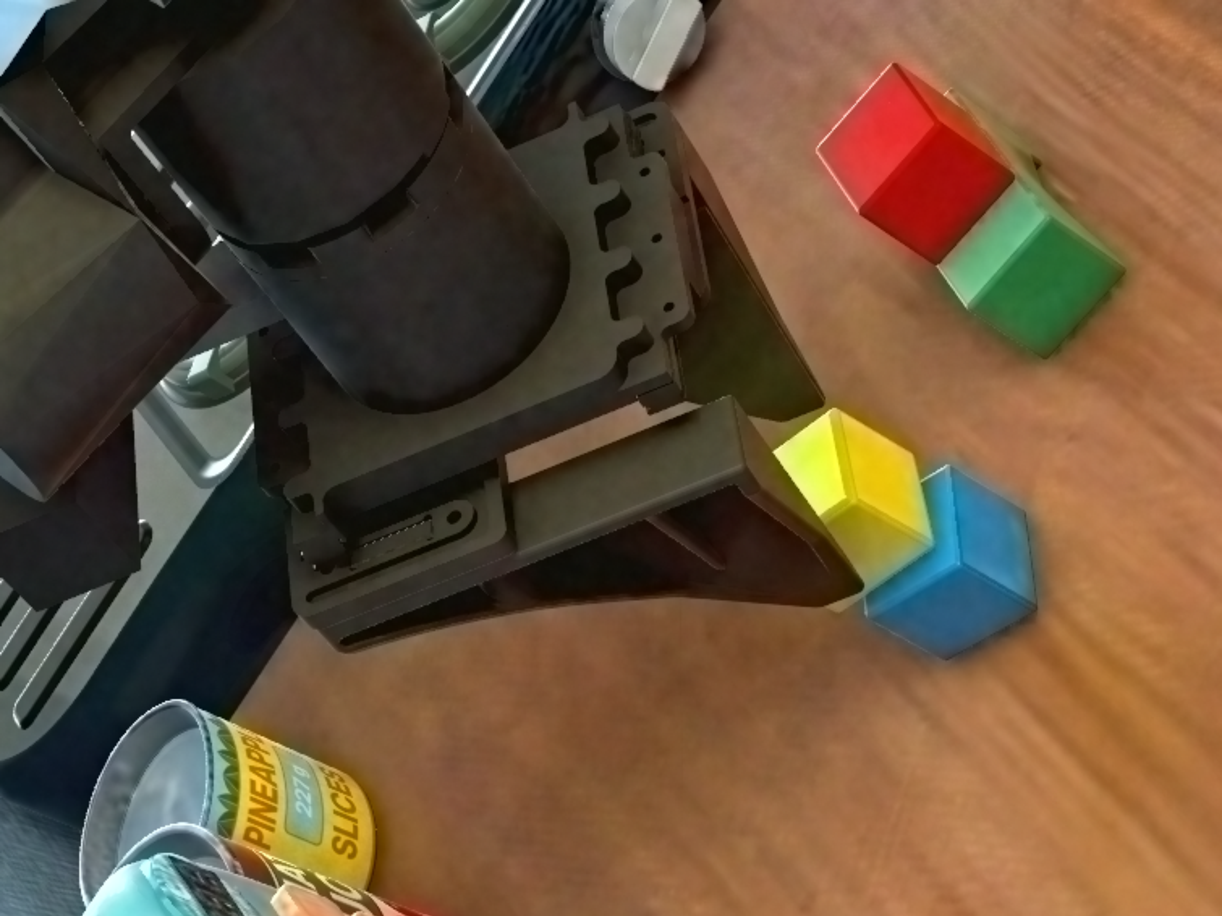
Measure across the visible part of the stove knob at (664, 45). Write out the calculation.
Actual size ≈ 2.9 cm
Edge pixels: (605, 45), (702, 45)
Size in pixels = 702 - 605 = 97 px
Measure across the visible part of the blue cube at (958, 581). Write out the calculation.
Actual size ≈ 4.0 cm
Edge pixels: (922, 648), (1005, 498)
Size in pixels = √((1005 - 922)² + (648 - 498)²) = 171 px
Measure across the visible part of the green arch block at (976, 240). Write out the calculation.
Actual size ≈ 3.1 cm
Edge pixels: (939, 270), (1043, 188)
Size in pixels = √((1043 - 939)² + (270 - 188)²) = 132 px
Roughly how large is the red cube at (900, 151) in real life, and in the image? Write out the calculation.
Actual size ≈ 4.1 cm
Edge pixels: (851, 108), (978, 221)
Size in pixels = √((978 - 851)² + (221 - 108)²) = 170 px
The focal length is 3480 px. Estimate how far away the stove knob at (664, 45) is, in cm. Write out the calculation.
Depth = focal length × actual size / size in pixels = 3480 × 2.9 / 97 = 104.0 cm
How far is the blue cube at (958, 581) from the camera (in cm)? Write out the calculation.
Depth = focal length × actual size / size in pixels = 3480 × 4.0 / 171 = 81.4 cm
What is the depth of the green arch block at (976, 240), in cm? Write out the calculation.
Depth = focal length × actual size / size in pixels = 3480 × 3.1 / 132 = 81.7 cm
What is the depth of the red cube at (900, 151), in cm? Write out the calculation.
Depth = focal length × actual size / size in pixels = 3480 × 4.1 / 170 = 83.9 cm
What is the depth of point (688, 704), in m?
0.891
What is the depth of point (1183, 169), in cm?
83.1
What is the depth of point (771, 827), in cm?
85.4
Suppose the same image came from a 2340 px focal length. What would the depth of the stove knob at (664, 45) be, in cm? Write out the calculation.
Depth = focal length × actual size / size in pixels = 2340 × 2.9 / 97 = 70.0 cm
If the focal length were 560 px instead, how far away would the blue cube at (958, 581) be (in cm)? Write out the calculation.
Depth = focal length × actual size / size in pixels = 560 × 4.0 / 171 = 13.1 cm
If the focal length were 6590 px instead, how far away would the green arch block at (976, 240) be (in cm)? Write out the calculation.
Depth = focal length × actual size / size in pixels = 6590 × 3.1 / 132 = 154.8 cm
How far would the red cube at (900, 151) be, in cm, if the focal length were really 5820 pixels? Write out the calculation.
Depth = focal length × actual size / size in pixels = 5820 × 4.1 / 170 = 140.4 cm
